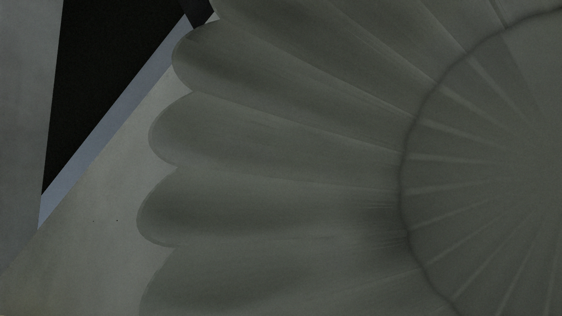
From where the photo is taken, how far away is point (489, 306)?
13.8 centimetres

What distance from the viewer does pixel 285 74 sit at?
0.164 meters

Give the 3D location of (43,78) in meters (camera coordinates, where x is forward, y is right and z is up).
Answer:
(0.526, -0.252, 0.085)

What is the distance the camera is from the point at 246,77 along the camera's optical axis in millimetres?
166

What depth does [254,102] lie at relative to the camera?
16.1 cm

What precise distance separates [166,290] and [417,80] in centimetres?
10.4

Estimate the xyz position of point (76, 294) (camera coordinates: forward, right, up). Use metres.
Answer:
(0.274, -0.113, -0.075)

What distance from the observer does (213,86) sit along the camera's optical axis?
0.528 feet

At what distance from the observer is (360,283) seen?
146mm

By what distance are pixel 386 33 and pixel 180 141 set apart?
0.076 m

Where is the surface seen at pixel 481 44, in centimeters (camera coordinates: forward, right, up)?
(16.0, 6.5, 3.7)

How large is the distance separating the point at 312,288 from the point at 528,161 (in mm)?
72

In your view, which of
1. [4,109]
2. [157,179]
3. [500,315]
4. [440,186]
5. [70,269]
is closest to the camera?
[500,315]

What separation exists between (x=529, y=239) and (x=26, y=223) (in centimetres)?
44.7

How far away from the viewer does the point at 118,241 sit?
263mm

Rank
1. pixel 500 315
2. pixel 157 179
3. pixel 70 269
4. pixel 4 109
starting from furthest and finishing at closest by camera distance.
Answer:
pixel 4 109, pixel 70 269, pixel 157 179, pixel 500 315

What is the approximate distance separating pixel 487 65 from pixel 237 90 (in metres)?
0.080

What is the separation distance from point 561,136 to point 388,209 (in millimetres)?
54

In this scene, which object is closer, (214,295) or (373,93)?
(214,295)

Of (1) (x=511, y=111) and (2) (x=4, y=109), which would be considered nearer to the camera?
(1) (x=511, y=111)

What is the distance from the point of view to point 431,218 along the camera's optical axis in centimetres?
15.5

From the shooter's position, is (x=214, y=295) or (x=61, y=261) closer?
(x=214, y=295)

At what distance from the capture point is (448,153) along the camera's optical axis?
15.7 centimetres
